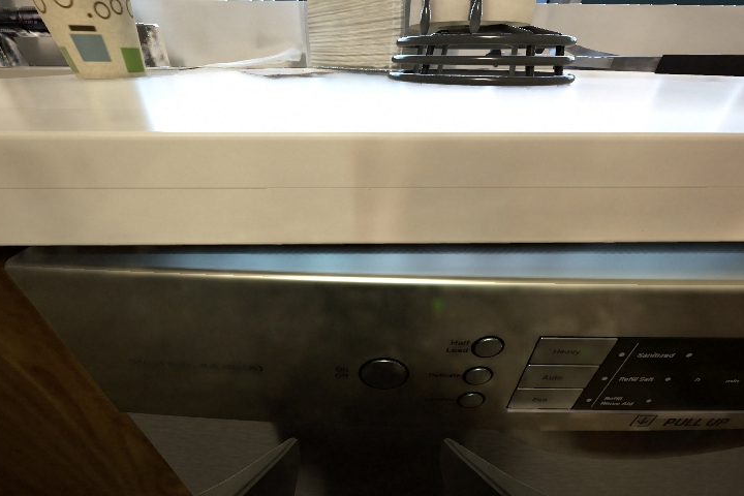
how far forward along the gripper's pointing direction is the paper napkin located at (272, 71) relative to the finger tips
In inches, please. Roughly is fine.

14

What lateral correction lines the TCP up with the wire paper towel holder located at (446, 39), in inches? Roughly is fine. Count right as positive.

+2

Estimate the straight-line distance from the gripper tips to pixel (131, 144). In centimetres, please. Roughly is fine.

12

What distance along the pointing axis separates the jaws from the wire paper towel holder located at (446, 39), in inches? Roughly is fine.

8

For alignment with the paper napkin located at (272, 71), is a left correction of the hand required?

Yes.

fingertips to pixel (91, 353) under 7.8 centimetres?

No.

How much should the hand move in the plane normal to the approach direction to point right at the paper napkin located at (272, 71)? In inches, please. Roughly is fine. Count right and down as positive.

[-5, -7]

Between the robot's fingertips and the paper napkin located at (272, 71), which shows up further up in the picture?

The paper napkin located at (272, 71).

